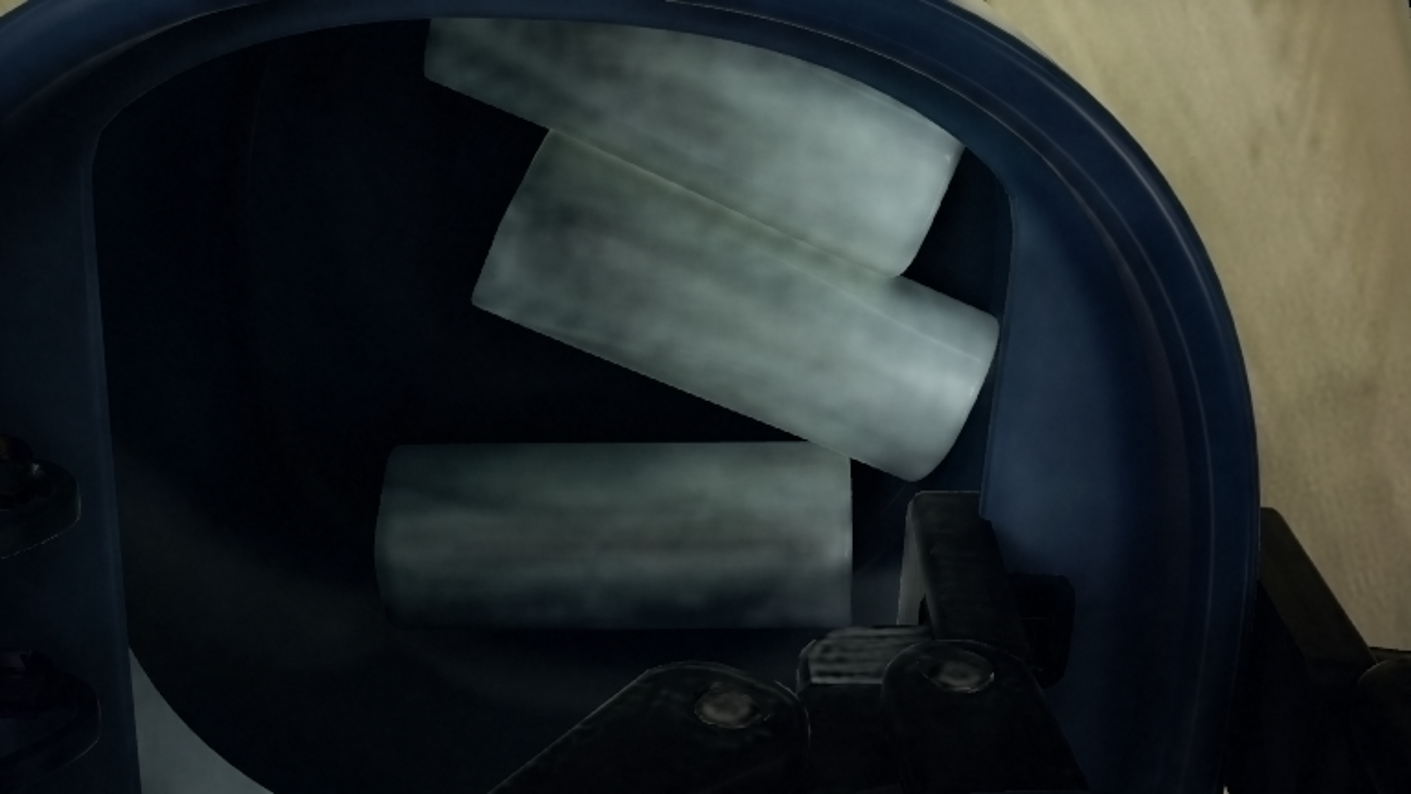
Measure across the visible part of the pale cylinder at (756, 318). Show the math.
Real size ≈ 7.7 cm
Edges: (505, 213), (970, 409)
Size in the image = √((970 − 505)² + (409 − 213)²) = 505 px
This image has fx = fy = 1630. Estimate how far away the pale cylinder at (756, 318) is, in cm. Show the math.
Depth = focal length × real size ÷ size in the image = 1630 × 7.7 ÷ 505 = 24.9 cm
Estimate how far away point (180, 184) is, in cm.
24.8
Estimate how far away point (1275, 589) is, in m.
0.146
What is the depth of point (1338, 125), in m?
0.275
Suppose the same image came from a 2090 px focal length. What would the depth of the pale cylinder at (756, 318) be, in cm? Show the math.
Depth = focal length × real size ÷ size in the image = 2090 × 7.7 ÷ 505 = 31.9 cm
